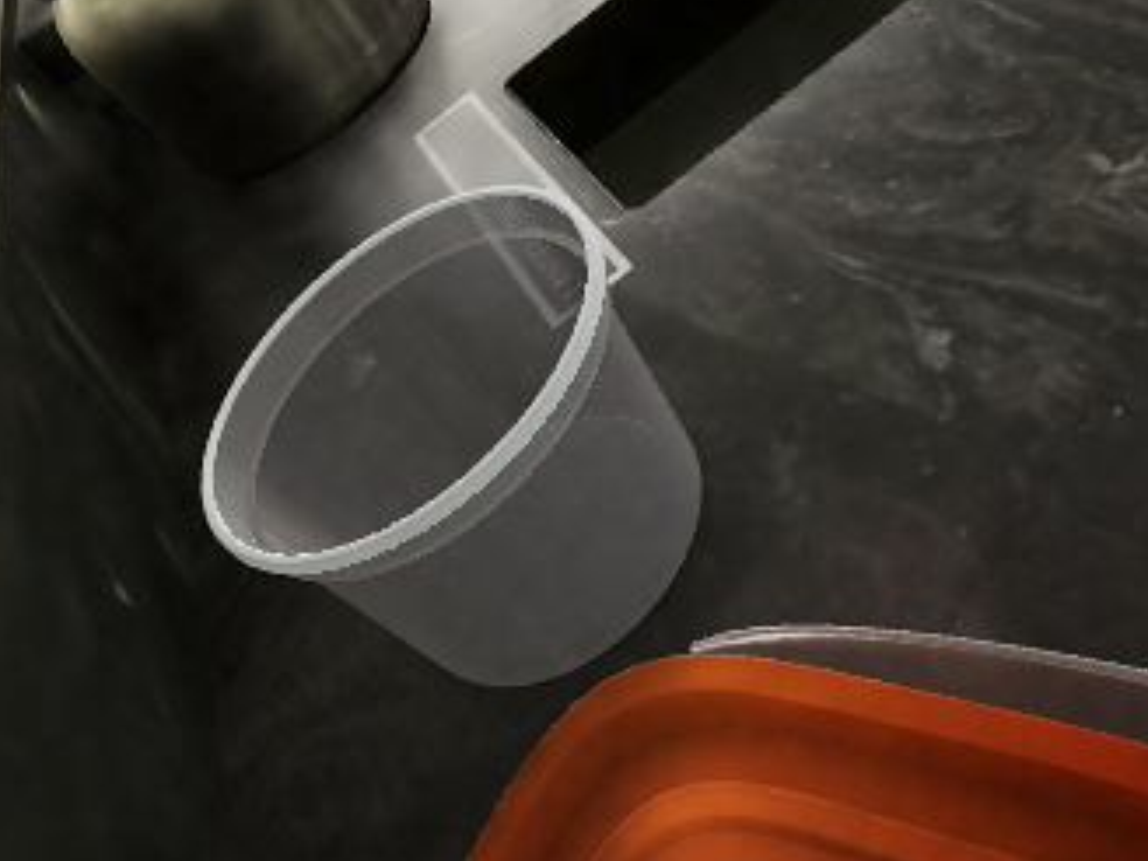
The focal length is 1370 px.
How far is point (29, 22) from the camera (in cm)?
75.5
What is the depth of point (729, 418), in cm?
36.6
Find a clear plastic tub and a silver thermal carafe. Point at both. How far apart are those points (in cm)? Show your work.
Clear plastic tub: at (414, 418), depth ≈ 39.7 cm
Silver thermal carafe: at (215, 29), depth ≈ 59.7 cm
Difference across the image ≈ 17.5 cm
Depth difference = 59.7 - 39.7 = 20.0 cm
Straight-line distance = √(difference across the image² + depth difference²) = √(17.5² + 20.0²) = 26.6 cm
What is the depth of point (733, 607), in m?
0.322
